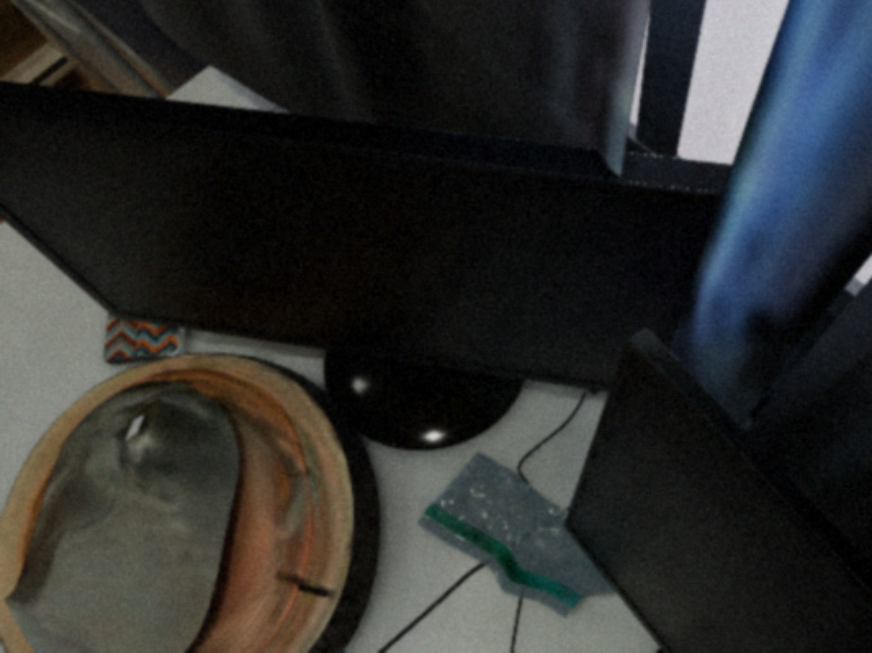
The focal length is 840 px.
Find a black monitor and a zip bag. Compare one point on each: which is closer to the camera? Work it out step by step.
Black monitor: pixel (751, 539), depth ≈ 45.1 cm
Zip bag: pixel (530, 544), depth ≈ 80.2 cm
Depths: 45.1 < 80.2
Closer to the camera: black monitor
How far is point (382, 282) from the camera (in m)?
0.643
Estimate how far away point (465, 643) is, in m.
0.780
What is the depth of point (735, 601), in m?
0.516
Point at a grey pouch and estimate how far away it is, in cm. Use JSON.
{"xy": [179, 450], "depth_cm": 75.0}
